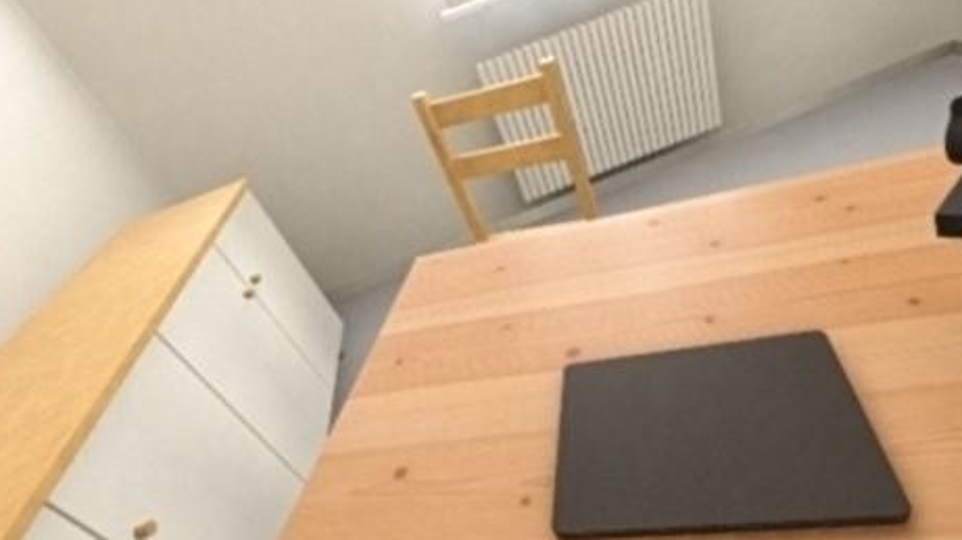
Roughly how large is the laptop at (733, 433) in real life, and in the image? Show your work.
Real size ≈ 30.4 cm
Opposite edges: (557, 442), (871, 426)
Apparent size = √((871 − 557)² + (442 − 426)²) = 314 px
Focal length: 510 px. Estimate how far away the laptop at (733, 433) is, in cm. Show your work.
Distance = focal length × real size ÷ apparent size = 510 × 30.4 ÷ 314 = 49.4 cm
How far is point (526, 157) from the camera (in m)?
1.381
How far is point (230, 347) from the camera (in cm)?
129.7
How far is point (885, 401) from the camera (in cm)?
50.2
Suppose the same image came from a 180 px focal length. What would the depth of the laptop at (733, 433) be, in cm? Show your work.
Distance = focal length × real size ÷ apparent size = 180 × 30.4 ÷ 314 = 17.4 cm
